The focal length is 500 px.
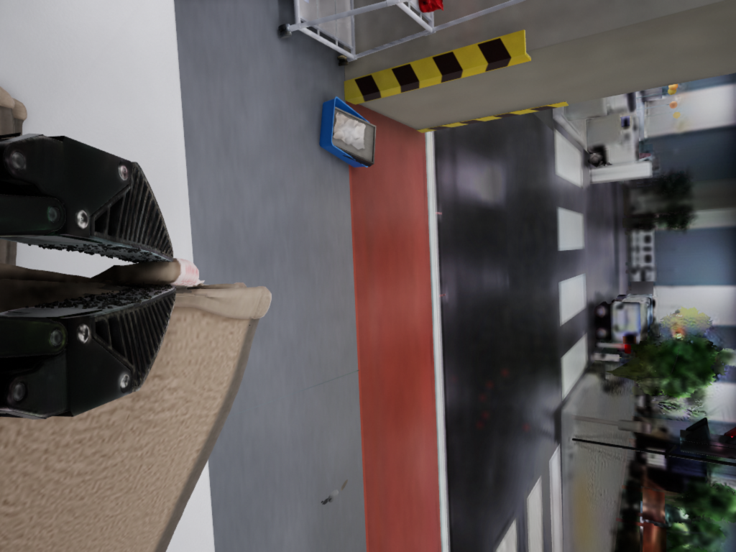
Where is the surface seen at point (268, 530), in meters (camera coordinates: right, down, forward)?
(-0.355, 0.910, 1.777)

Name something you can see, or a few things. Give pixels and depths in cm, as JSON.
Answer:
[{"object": "rack", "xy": [333, 17], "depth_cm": 177.1}, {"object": "paper", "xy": [338, 134], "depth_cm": 209.1}, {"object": "blue bin", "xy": [327, 112], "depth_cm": 206.8}]

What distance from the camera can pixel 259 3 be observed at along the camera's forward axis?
1788 millimetres

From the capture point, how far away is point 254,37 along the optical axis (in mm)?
1764

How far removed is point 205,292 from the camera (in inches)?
8.76

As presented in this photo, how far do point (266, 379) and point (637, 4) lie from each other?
1.77 m

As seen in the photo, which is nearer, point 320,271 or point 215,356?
point 215,356

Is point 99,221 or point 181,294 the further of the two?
point 181,294

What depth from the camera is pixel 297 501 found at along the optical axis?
6.286ft

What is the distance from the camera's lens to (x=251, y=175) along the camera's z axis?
173.9 cm

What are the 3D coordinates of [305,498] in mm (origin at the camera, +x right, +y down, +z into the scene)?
(-247, 872, 1953)

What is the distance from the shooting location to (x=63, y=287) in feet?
0.54

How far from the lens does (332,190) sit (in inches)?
84.53

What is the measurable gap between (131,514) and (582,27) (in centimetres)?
195.4

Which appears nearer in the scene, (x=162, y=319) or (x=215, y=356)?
(x=162, y=319)

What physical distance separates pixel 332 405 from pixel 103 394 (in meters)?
2.05

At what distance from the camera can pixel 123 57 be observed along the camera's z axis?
493 mm

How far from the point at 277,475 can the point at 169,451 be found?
1715mm
